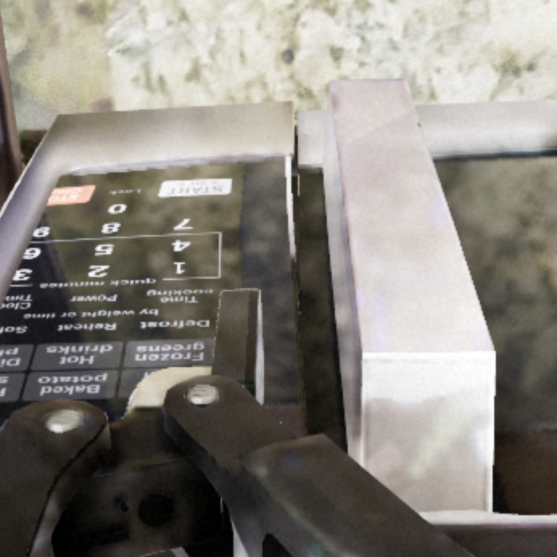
depth diff pixel 390,292 - pixel 44,549: 8 centimeters
est. distance pixel 187,31 to pixel 44,549: 30 centimeters
pixel 13,367 camera depth: 21 centimeters
foreground pick, pixel 391,285 vs pixel 187,31: pixel 391,285
